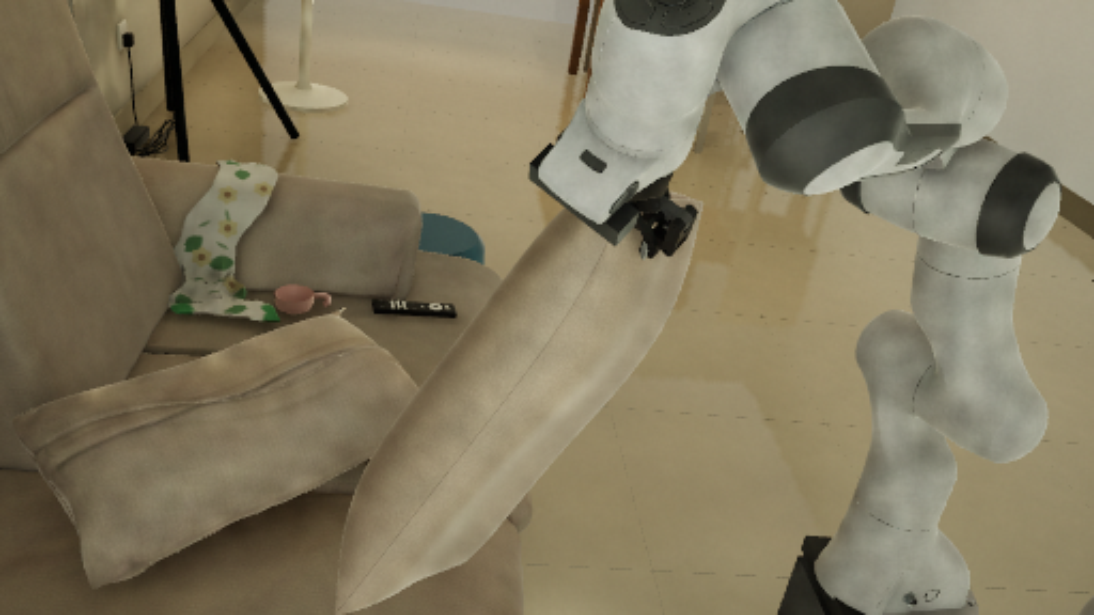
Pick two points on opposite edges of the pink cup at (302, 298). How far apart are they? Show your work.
True size: about 10.0 cm
Edges: (276, 298), (331, 298)
Size in the image = 331 - 276 = 55 px
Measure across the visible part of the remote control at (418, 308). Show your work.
True size: about 15.6 cm
Edges: (371, 306), (454, 311)
Size in the image = sqrt((454 - 371)^2 + (311 - 306)^2) = 83 px
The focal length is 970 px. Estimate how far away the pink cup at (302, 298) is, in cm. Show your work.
Distance = focal length * true size / size in the image = 970 * 10.0 / 55 = 176.4 cm
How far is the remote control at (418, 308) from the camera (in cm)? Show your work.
Distance = focal length * true size / size in the image = 970 * 15.6 / 83 = 182.3 cm
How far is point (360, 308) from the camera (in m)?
1.827
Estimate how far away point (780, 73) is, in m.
0.634
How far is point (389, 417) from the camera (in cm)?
137.1
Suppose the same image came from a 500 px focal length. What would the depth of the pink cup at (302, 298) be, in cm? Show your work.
Distance = focal length * true size / size in the image = 500 * 10.0 / 55 = 90.9 cm
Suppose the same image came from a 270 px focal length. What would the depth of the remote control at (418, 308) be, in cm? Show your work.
Distance = focal length * true size / size in the image = 270 * 15.6 / 83 = 50.7 cm
